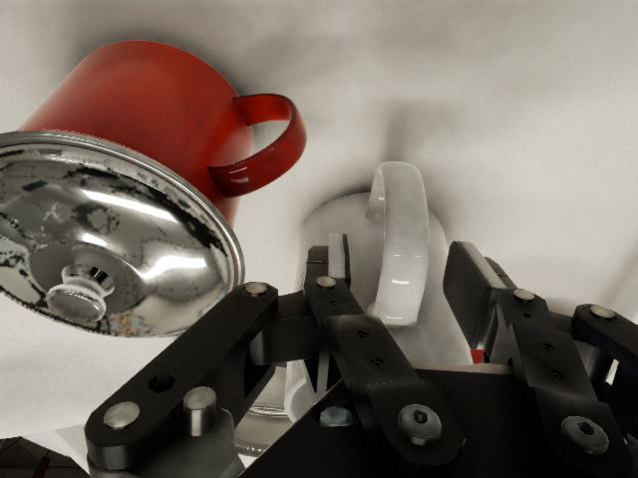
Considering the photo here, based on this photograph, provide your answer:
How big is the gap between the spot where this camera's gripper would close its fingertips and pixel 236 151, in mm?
73

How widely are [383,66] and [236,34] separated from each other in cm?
5.9

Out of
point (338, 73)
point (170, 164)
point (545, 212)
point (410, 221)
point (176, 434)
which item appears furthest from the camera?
point (545, 212)

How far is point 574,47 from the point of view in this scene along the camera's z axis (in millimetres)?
179

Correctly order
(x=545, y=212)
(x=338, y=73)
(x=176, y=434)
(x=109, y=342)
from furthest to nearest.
(x=109, y=342), (x=545, y=212), (x=338, y=73), (x=176, y=434)

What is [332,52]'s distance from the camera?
7.22 inches

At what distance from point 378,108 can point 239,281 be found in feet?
0.325

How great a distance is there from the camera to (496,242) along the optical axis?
0.257m

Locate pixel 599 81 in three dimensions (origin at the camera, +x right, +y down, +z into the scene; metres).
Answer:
(0.115, -0.065, 0.189)

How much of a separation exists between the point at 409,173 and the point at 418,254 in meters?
0.036

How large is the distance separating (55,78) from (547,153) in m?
0.221

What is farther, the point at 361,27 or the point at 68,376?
the point at 68,376

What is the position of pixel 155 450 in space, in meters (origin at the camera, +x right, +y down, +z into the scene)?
(-0.027, 0.036, 0.077)

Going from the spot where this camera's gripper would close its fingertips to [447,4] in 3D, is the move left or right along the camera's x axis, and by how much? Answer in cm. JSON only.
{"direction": "right", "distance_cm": 1.9}

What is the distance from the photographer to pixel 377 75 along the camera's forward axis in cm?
19.0

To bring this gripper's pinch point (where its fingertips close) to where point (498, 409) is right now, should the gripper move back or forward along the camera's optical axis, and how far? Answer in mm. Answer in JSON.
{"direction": "back", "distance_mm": 84}

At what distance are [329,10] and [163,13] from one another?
6.3 centimetres

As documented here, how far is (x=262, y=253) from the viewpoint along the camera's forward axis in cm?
27.0

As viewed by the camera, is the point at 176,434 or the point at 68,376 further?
the point at 68,376

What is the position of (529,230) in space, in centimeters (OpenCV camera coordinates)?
(11.4, -0.5, 25.0)

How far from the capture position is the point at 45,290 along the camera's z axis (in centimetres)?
14.8

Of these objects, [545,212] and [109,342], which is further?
[109,342]

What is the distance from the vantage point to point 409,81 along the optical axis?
0.191m

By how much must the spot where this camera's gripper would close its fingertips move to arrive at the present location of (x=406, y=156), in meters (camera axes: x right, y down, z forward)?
(0.013, -0.047, 0.047)

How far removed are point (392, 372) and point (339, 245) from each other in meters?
0.072

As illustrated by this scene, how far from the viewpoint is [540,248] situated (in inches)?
10.21

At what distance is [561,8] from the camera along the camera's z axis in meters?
0.169
